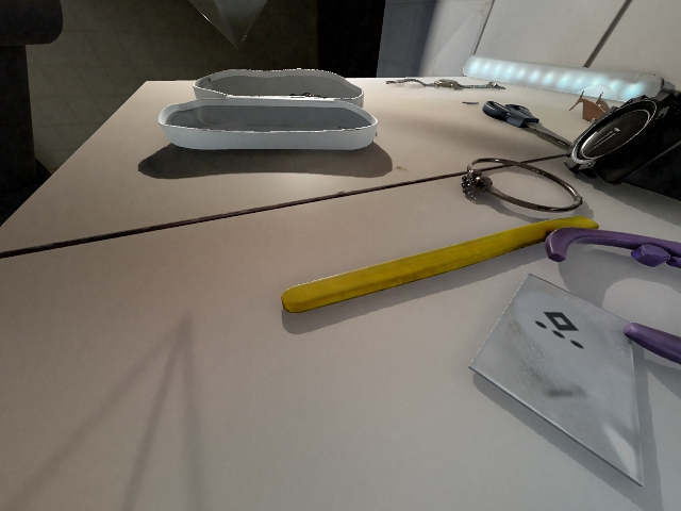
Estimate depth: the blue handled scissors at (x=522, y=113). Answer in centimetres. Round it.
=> 24 centimetres.
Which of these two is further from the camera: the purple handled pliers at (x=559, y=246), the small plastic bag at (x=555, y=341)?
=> The purple handled pliers.
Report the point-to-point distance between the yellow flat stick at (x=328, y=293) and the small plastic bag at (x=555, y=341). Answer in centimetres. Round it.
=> 7 centimetres.
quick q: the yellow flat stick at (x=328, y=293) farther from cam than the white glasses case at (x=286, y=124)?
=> No.
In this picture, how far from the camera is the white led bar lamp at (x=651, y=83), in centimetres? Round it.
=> 33 centimetres.
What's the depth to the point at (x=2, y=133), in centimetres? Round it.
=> 35 centimetres.
